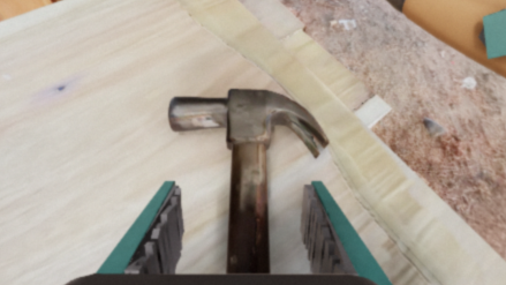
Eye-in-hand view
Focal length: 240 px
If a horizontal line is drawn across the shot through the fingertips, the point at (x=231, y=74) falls above it.
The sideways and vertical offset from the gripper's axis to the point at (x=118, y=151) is 104 mm left and 16 mm down.
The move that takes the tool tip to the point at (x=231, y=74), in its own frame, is 14 mm left, 40 mm up and 160 mm forward.
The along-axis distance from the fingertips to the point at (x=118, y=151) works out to 97 mm.
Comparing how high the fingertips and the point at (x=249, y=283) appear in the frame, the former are higher.
